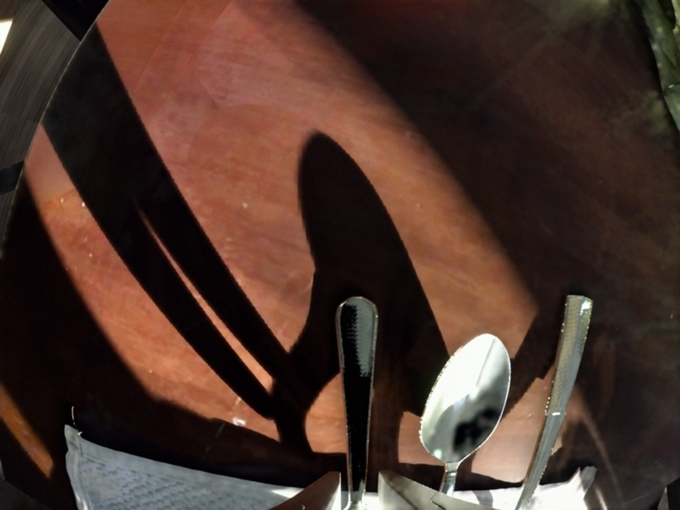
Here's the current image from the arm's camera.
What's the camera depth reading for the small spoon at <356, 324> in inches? The camera is 4.3 inches from the small spoon at <356, 324>.
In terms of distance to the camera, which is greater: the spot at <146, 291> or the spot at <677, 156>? The spot at <677, 156> sits farther back.
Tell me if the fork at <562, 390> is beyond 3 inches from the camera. Yes
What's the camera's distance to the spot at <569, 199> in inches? Looks like 4.7 inches.
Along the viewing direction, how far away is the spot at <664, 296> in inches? The depth is 5.0 inches.
